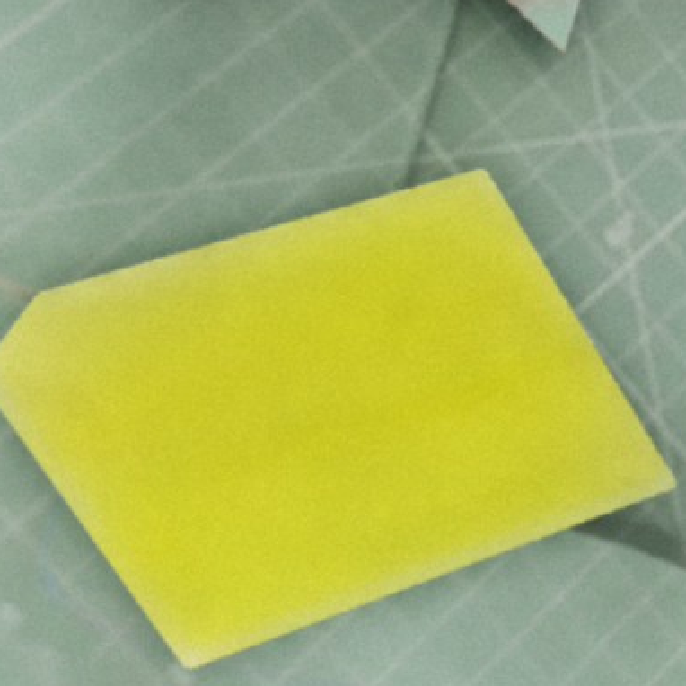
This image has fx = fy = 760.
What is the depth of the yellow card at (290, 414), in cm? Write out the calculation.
Actual size ≈ 9.8 cm
Endpoints: (64, 499), (570, 310)
Size in pixels = √((570 - 64)² + (499 - 310)²) = 540 px
Depth = focal length × actual size / size in pixels = 760 × 9.8 / 540 = 13.8 cm
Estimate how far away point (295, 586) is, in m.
0.14
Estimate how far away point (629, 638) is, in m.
0.15
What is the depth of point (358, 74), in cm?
14.3
